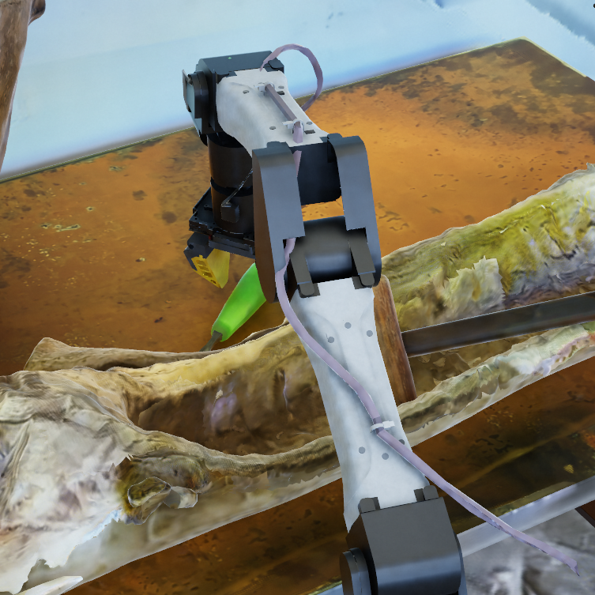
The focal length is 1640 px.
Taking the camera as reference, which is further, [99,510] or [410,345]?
[410,345]

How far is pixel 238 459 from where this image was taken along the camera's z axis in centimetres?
135.8

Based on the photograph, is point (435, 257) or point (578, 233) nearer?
point (435, 257)

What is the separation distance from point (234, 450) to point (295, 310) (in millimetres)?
223

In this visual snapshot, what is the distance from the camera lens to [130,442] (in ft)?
4.321

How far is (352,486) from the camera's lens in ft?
4.089

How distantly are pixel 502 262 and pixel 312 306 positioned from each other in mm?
404

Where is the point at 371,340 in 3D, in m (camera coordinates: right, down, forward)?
(0.059, 0.034, 1.294)

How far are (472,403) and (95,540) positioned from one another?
0.380 m

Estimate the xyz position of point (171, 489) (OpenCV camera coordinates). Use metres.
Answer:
(-0.099, 0.151, 1.285)

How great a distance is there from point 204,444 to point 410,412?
191 mm

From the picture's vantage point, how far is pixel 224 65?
4.886ft

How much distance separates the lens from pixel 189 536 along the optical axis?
4.478 feet

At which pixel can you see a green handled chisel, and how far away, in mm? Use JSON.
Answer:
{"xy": [240, 311], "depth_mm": 1661}

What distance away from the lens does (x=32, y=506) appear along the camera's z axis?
4.209 ft

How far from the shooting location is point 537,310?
152.2cm

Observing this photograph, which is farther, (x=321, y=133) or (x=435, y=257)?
(x=435, y=257)

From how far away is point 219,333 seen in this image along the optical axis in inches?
64.67
